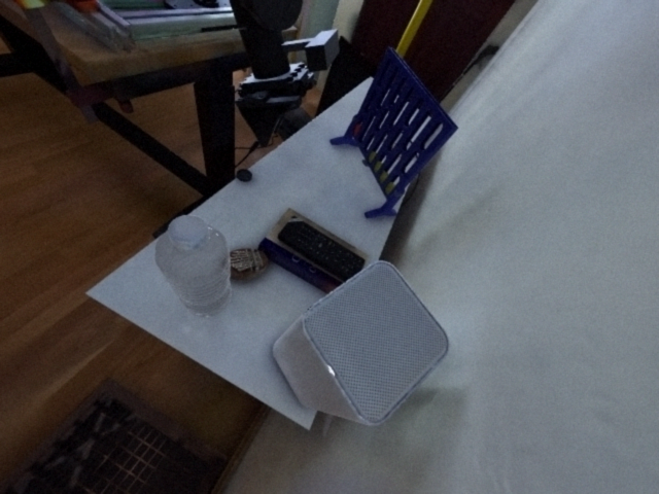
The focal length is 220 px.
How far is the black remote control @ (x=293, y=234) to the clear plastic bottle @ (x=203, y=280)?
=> Close to 19.8 cm.
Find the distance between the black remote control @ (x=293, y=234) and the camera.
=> Around 39.1 cm.
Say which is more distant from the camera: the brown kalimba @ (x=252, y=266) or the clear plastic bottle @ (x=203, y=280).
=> The brown kalimba, it's more distant.
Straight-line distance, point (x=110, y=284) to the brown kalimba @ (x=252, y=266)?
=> Roughly 18.8 cm in a straight line.
